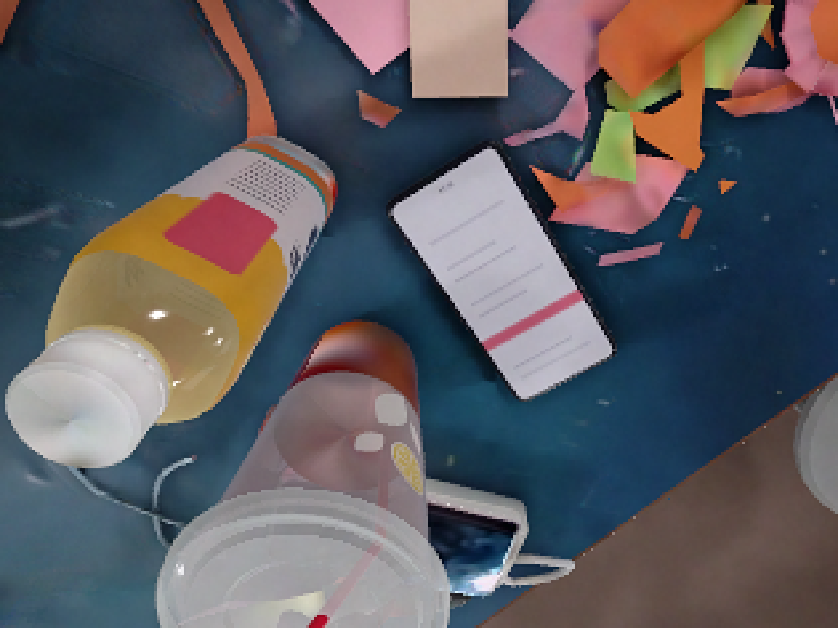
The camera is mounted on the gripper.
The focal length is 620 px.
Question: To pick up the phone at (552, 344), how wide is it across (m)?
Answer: 0.073 m

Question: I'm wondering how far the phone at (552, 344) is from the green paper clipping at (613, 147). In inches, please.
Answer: 4.8 in

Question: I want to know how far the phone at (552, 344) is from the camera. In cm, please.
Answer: 38.3 cm

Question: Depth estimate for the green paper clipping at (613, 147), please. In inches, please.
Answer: 13.2 in

